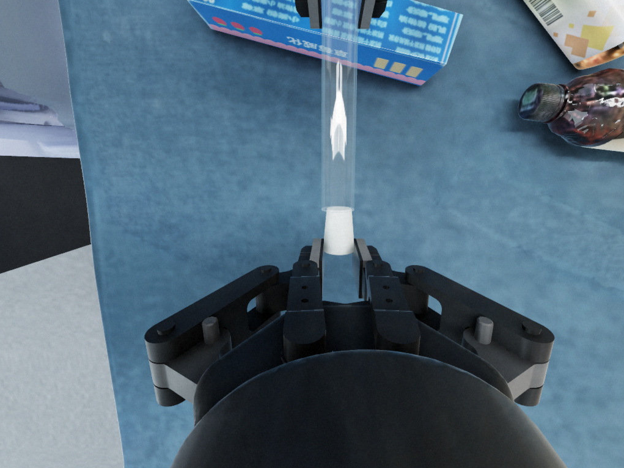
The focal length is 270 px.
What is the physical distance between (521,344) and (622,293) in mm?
351

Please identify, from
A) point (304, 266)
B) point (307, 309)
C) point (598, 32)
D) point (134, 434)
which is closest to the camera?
point (307, 309)

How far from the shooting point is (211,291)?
318mm

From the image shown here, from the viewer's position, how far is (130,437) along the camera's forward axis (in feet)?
1.22

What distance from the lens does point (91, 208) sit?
0.30 m

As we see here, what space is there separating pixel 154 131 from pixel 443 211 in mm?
308

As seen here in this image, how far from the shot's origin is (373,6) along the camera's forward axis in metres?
0.13

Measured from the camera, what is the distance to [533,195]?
0.27 m

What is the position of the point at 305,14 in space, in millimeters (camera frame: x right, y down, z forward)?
(-3, -119, 139)

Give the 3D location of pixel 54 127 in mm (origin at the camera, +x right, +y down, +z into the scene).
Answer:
(-389, -165, 432)

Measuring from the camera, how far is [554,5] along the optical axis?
205 mm

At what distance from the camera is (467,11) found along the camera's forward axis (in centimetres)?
23.3

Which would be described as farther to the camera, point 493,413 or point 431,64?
point 431,64

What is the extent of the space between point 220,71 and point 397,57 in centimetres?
16.7

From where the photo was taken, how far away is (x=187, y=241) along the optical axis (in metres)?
0.31

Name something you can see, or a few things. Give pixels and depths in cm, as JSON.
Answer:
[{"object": "dark brown bottle", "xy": [603, 105], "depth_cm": 19.6}, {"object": "clear glass tube", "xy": [340, 92], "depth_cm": 14.1}]

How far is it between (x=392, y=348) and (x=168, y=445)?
42.0 cm

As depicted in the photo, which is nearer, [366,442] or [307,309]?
[366,442]
